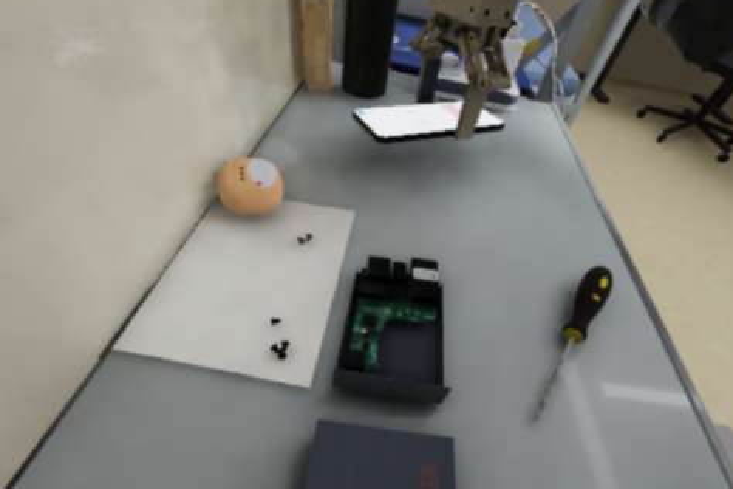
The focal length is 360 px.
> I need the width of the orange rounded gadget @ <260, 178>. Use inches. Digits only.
2.0
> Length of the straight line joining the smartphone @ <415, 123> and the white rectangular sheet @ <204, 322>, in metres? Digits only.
0.277
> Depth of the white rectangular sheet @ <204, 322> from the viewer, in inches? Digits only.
9.5
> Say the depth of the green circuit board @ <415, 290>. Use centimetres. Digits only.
26.9
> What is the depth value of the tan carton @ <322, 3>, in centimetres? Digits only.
43.0
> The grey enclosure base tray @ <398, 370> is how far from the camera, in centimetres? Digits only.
23.8
